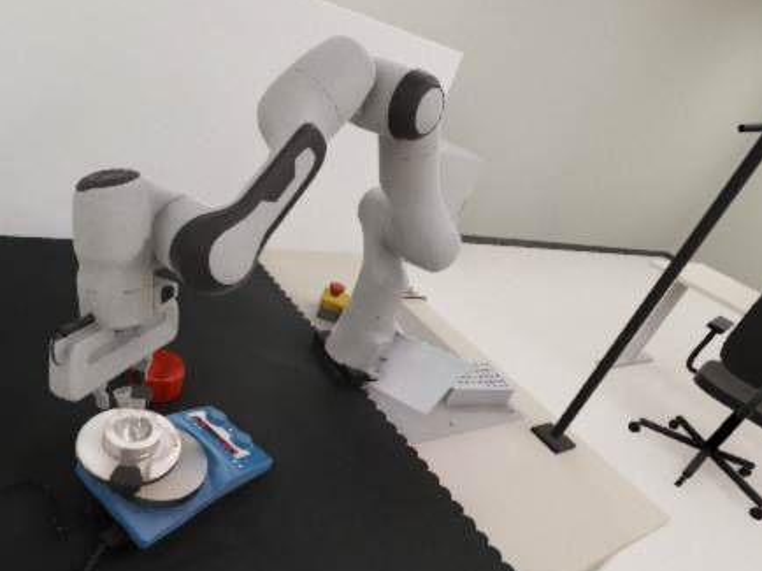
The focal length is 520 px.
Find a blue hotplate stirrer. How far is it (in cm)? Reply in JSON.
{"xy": [171, 501], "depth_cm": 69.9}
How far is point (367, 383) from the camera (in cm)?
120.8
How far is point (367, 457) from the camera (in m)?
1.00
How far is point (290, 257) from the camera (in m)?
1.70
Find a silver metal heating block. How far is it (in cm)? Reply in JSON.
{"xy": [123, 473], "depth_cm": 66.8}
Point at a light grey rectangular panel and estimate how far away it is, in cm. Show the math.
Position in the image: (427, 376)
Endpoints: (408, 405), (437, 348)
Size in pixels = √((437 − 408)² + (405 − 348)²) = 64 px
True size ≈ 14.6 cm
Depth = focal length × true size / size in pixels = 520 × 14.6 / 64 = 118.6 cm
